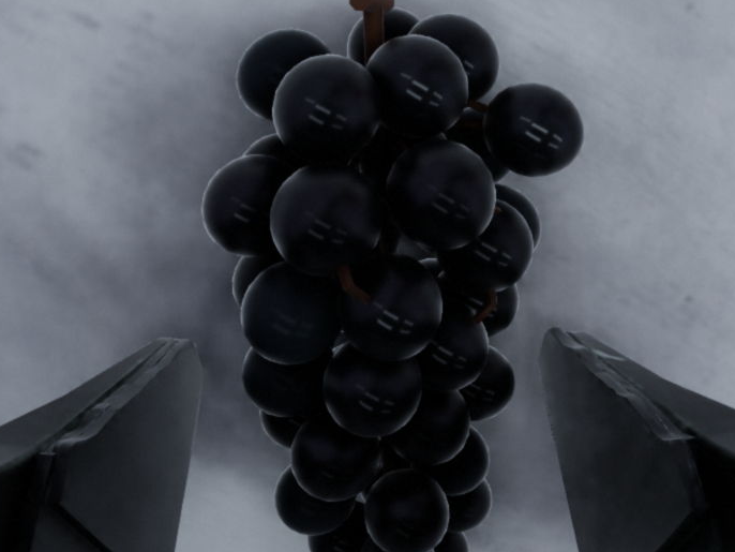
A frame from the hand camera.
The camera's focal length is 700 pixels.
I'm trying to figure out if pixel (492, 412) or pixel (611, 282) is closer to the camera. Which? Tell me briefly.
Pretty sure it's pixel (492, 412).
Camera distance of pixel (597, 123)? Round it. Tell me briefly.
Roughly 6 inches from the viewpoint.
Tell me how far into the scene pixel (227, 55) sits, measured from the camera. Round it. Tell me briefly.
6 inches or so.
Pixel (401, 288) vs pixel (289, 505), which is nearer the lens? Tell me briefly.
Pixel (401, 288) is closest.
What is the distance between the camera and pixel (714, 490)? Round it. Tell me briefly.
I'd say 3 inches.
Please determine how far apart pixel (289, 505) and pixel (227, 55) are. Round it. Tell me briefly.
About 4 inches, straight-line.
